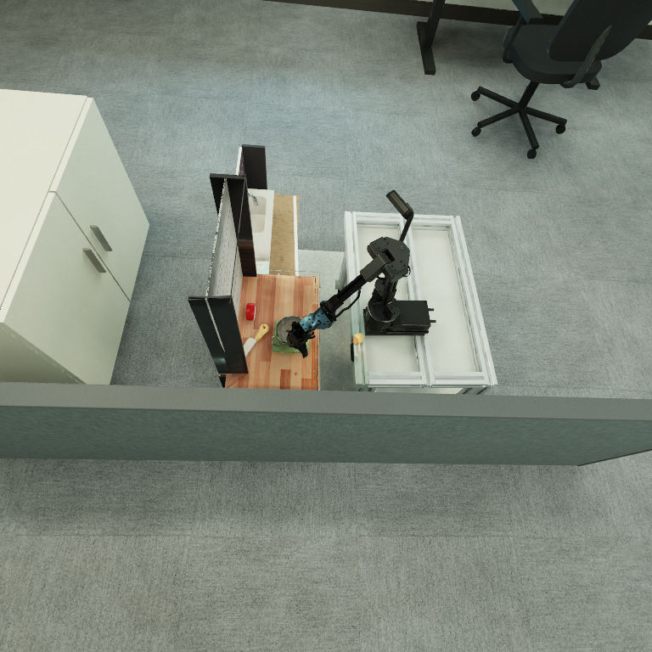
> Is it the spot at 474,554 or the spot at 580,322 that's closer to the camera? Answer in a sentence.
It's the spot at 474,554.
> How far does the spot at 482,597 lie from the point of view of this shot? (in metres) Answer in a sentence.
The camera is 1.45 m from the spot at 482,597.
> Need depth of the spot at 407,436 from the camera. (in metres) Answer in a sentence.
That's 1.17 m.
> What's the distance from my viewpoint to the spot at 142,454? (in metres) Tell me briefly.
1.44 m, roughly.
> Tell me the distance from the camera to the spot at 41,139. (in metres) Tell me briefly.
Roughly 1.29 m.
